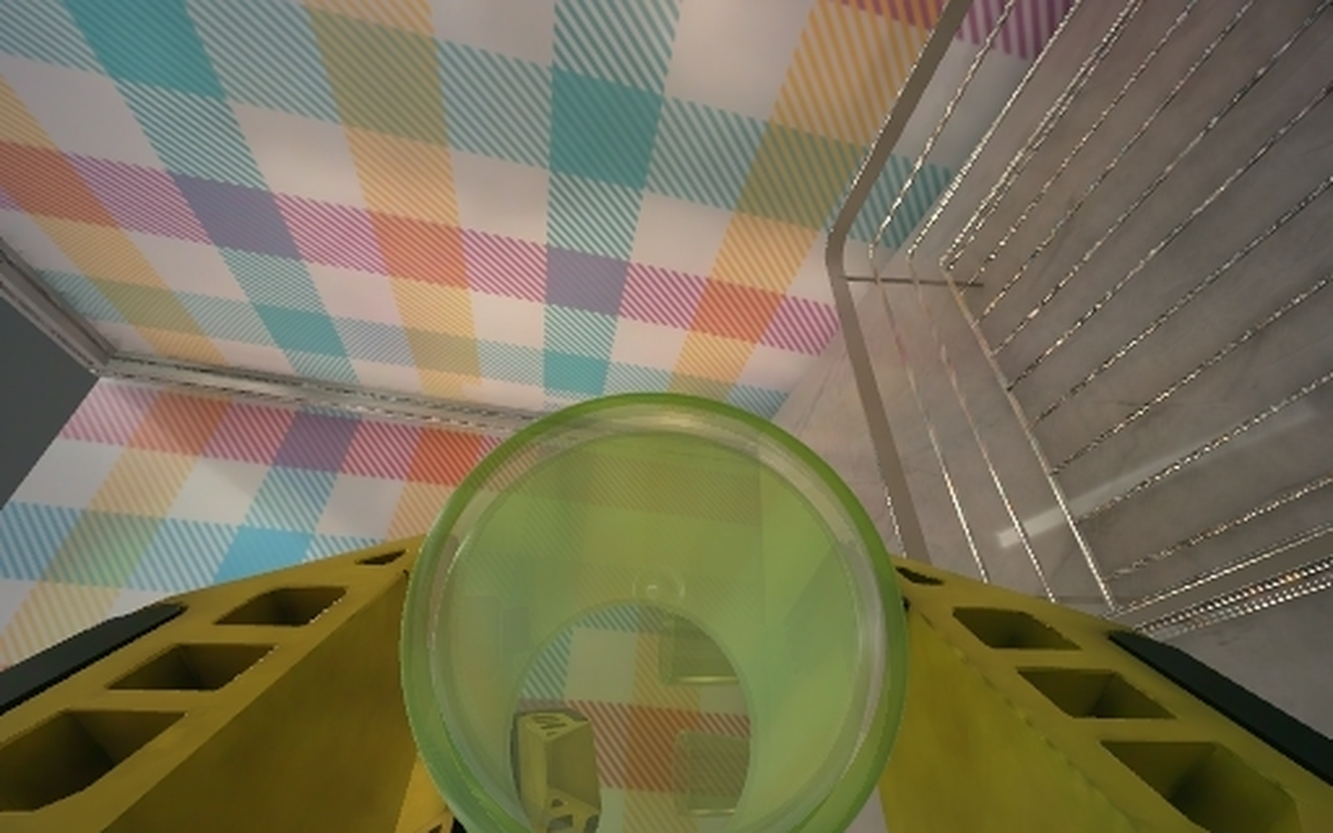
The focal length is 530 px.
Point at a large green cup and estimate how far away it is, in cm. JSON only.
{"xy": [766, 678], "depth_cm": 6.0}
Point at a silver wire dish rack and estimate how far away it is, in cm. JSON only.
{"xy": [1303, 547], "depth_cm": 12.2}
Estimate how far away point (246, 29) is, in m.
0.396
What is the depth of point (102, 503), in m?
0.667
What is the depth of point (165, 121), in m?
0.457
